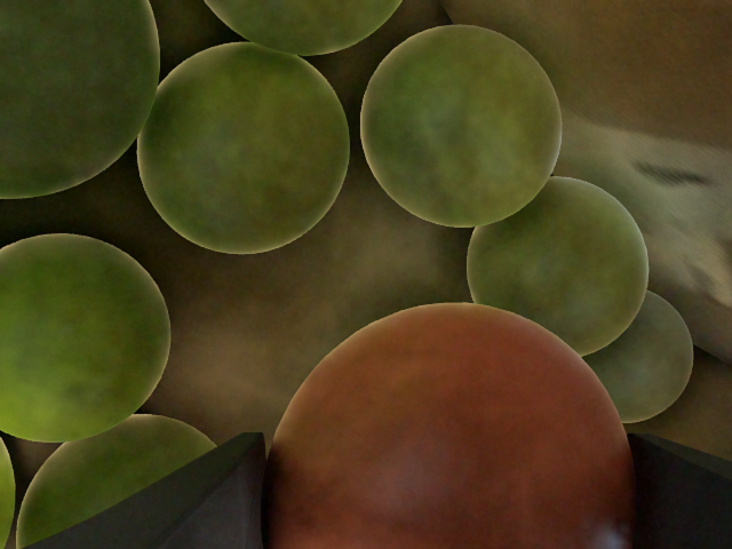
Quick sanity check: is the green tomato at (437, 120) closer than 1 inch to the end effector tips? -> No.
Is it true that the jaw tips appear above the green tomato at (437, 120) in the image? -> No.
